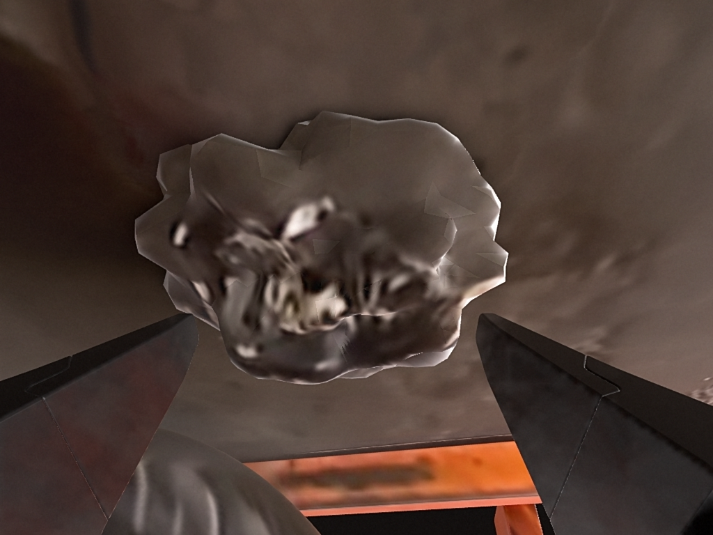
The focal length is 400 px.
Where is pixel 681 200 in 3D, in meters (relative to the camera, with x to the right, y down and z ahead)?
(0.104, -0.021, 0.129)

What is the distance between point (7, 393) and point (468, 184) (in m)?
0.113

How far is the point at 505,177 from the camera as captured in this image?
12.1 centimetres

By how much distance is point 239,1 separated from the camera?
83 mm

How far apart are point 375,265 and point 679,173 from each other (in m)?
0.096

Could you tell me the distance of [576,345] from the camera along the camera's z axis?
203 millimetres

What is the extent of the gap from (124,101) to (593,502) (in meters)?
0.133

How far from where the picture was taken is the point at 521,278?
160 mm

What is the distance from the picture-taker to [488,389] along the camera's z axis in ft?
0.803

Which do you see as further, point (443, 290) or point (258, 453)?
point (258, 453)

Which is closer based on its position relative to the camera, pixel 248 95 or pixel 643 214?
pixel 248 95

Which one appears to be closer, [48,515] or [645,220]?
[48,515]

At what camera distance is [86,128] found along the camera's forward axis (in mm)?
104

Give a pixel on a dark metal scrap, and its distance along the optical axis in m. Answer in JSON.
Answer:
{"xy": [341, 216], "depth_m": 0.108}

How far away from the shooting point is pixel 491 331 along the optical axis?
0.111m

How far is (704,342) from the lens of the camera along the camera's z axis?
0.202m

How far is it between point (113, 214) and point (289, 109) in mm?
70

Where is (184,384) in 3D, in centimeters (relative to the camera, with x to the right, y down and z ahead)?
(-9.7, 6.6, 22.8)
